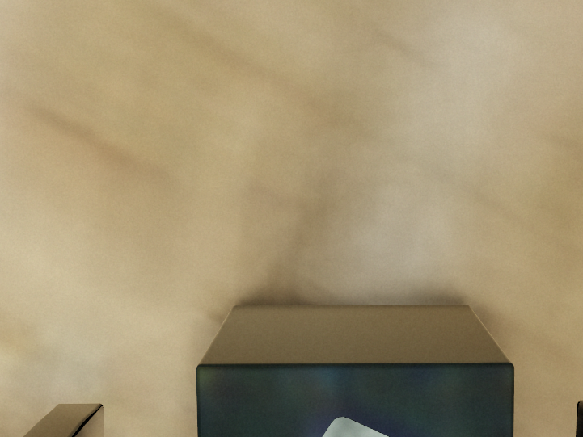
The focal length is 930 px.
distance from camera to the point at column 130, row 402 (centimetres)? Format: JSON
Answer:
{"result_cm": 19.7}
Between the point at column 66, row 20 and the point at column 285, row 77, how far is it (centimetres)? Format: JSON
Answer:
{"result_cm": 4.5}
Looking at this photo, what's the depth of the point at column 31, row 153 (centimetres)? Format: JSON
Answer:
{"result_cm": 19.2}
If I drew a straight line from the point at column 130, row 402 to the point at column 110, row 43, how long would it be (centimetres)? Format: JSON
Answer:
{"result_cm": 7.5}
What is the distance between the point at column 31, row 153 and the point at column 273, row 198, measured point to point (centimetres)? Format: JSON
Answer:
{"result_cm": 5.0}
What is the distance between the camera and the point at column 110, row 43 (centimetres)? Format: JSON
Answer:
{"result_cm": 19.0}
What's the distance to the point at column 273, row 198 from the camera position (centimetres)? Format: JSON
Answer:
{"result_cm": 19.1}
